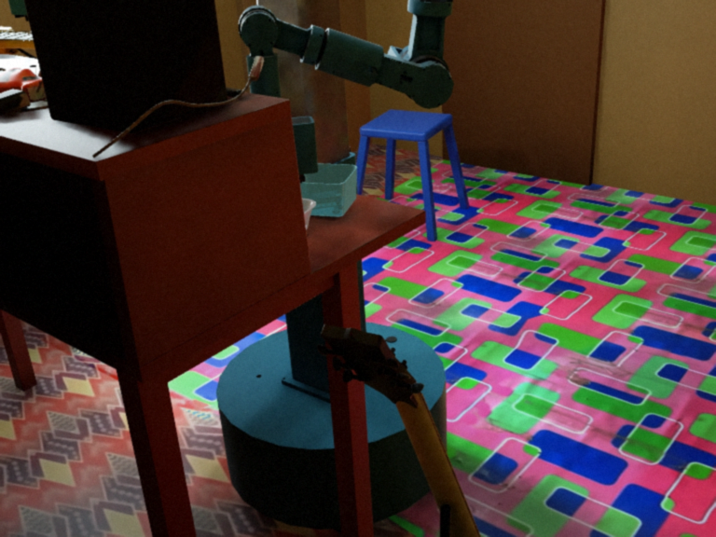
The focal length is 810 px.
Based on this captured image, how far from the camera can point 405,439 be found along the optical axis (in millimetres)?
1801

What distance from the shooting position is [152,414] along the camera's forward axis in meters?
1.136

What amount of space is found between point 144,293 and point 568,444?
1.466m

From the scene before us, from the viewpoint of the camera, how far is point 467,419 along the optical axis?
2259 mm

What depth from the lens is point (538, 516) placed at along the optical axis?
1.916 m

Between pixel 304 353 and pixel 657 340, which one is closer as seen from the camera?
pixel 304 353

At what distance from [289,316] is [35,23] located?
1001mm

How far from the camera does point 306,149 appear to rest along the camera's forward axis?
4.273 feet

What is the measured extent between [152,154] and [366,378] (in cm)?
37.0

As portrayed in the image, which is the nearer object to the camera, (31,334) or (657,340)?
(657,340)

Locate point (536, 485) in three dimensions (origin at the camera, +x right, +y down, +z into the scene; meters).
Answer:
(0.440, 0.535, 2.009)

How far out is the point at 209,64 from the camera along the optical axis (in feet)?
3.473

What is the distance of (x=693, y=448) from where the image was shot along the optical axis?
208.4cm

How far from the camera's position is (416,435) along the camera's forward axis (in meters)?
1.081

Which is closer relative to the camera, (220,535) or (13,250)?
(13,250)

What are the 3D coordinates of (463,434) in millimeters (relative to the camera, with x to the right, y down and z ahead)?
(286, 449, 2200)

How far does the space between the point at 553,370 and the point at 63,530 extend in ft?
4.641
